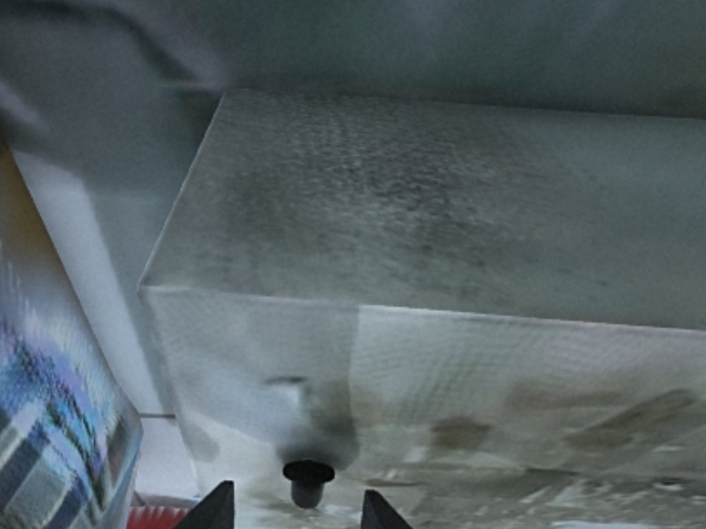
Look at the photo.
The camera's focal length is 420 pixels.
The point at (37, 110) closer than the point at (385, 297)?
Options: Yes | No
No
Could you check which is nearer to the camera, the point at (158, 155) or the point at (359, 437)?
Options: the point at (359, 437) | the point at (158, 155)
the point at (359, 437)
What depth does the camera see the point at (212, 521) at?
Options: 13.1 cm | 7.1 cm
7.1 cm
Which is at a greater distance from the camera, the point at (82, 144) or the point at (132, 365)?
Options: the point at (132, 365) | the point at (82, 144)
the point at (132, 365)
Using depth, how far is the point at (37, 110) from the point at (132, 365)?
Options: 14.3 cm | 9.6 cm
14.3 cm
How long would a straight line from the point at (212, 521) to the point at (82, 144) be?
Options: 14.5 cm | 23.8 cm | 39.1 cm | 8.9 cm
14.5 cm
